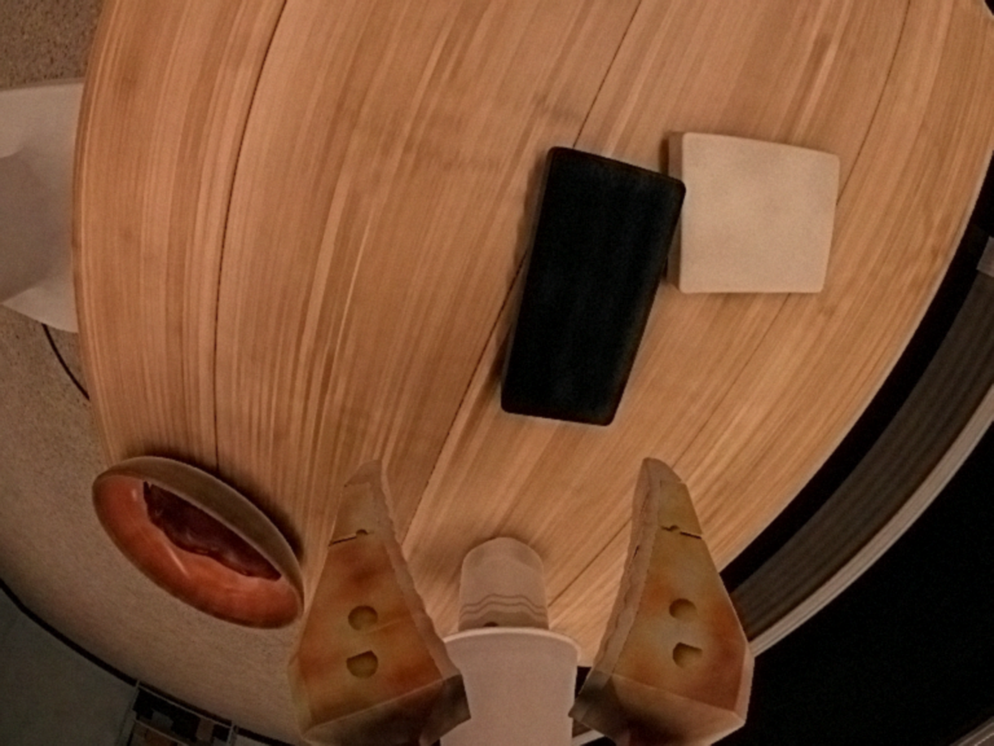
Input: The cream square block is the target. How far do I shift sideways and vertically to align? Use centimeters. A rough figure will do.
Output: 12 cm to the right and 10 cm up in the gripper frame.
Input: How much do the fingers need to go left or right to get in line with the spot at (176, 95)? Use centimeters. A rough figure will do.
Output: It's 18 cm to the left.
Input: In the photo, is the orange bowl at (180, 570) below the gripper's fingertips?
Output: Yes.
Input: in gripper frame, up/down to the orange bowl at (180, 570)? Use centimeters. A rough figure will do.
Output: It's 22 cm down.
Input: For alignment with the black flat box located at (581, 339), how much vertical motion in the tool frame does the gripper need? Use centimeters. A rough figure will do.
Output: It's 2 cm up.
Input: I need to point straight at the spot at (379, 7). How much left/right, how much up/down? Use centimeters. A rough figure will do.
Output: I'd say 6 cm to the left and 18 cm up.
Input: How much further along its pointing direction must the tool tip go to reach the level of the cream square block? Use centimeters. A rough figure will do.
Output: I'd say 7 cm.
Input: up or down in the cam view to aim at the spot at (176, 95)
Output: Up in the wrist-cam view.
